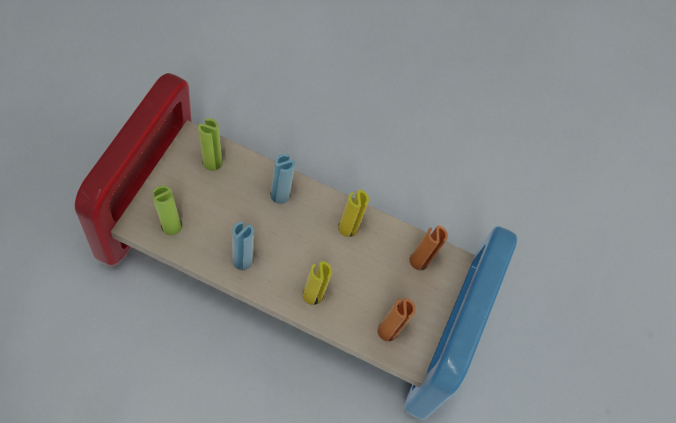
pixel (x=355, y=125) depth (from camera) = 22.7 inches
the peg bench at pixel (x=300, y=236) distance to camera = 18.7 inches
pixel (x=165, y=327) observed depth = 19.4 inches
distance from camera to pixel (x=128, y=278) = 19.8 inches
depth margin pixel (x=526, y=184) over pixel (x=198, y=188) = 3.7 inches
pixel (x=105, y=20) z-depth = 23.3 inches
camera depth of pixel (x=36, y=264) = 19.7 inches
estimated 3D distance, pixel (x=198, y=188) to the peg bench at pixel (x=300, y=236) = 2.8 inches
